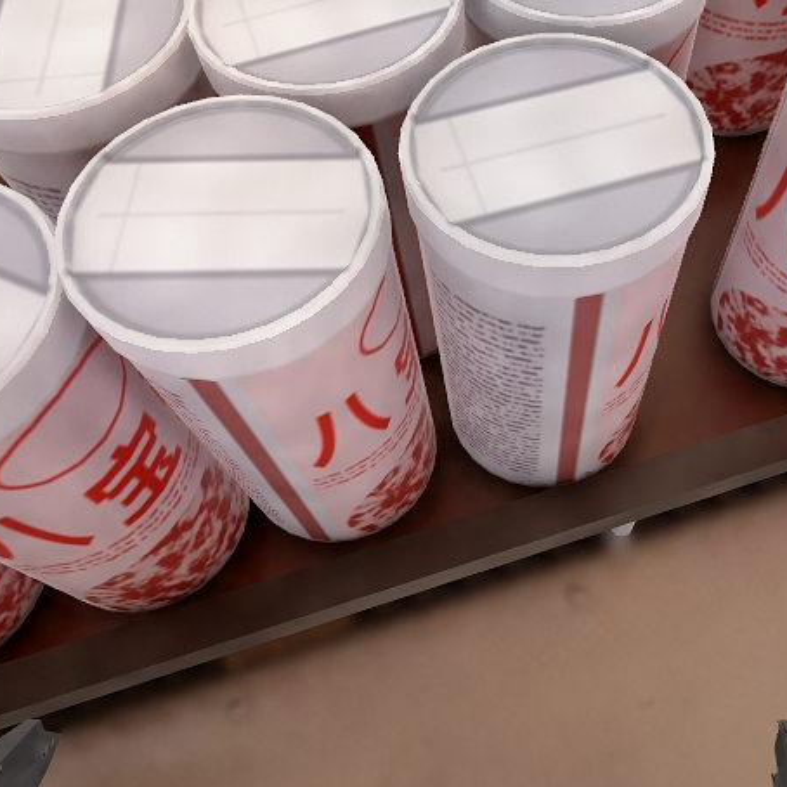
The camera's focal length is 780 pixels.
- required jaw opening for the white lidded can at 286,385: 0.06 meters.
- the white lidded can at 286,385 end-to-end length: 0.12 meters.
- camera depth of the white lidded can at 286,385: 0.16 meters.
